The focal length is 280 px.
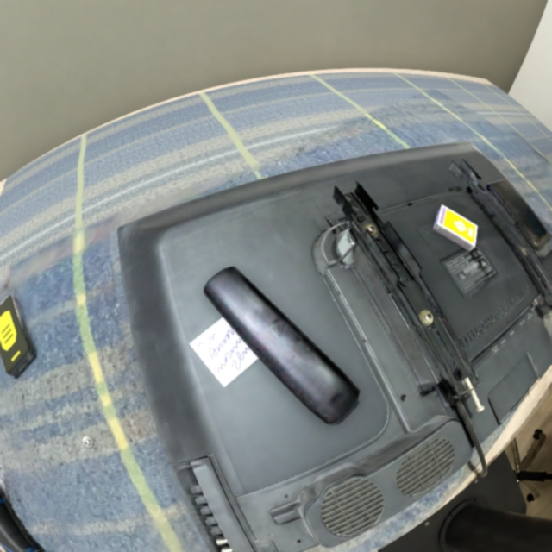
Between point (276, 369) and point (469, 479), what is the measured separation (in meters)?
0.284

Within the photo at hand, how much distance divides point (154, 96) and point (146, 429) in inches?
27.48

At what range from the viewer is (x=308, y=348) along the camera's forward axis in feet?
0.771

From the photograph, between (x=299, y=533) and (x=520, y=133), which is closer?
(x=299, y=533)

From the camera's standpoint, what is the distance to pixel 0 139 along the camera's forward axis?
0.389 meters

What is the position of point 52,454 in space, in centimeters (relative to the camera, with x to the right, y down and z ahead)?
(-27.4, 21.8, 22.0)

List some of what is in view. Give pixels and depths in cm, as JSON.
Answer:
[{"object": "power cable", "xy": [473, 438], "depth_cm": 19.3}, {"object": "black rounded bar", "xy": [288, 341], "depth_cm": 23.6}, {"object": "matchbox", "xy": [467, 229], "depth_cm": 27.0}]

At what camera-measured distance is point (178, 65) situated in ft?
1.692

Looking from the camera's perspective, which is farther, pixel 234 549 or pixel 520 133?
pixel 520 133

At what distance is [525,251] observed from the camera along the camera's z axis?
0.866 feet

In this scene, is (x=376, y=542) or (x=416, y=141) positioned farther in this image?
(x=416, y=141)

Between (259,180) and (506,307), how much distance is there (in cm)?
36.2

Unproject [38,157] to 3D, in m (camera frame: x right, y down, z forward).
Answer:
(-0.606, -0.303, 0.497)

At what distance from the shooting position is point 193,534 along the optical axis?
19.8cm

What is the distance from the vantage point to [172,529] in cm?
19.8

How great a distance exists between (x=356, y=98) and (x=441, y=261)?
0.528 meters

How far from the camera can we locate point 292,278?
0.287 meters

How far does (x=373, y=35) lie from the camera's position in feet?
2.019
